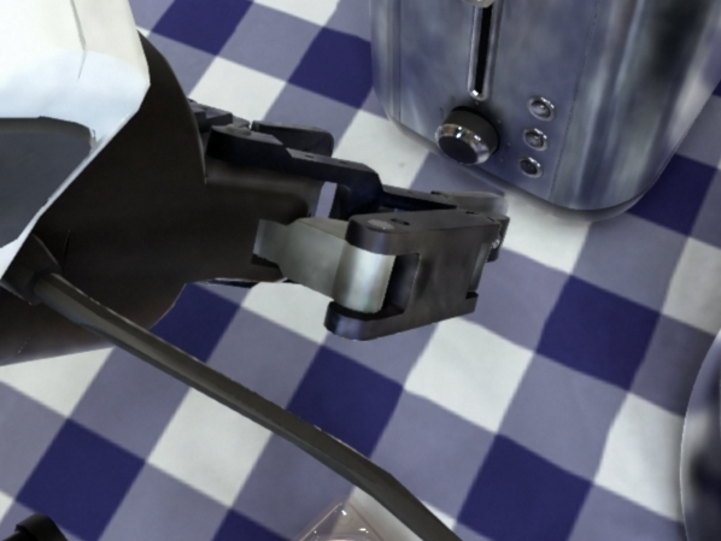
<question>So how far away from us is the point at (713, 33) in this picture? Answer in centimeters.</question>
<answer>about 29.8 cm</answer>
<question>what is distance between the point at (302, 348) and the point at (251, 430)
Answer in centimeters.</question>
<answer>about 4.3 cm</answer>
<question>The point at (198, 536) — depth? Answer in centimeters.</question>
<answer>about 35.1 cm</answer>
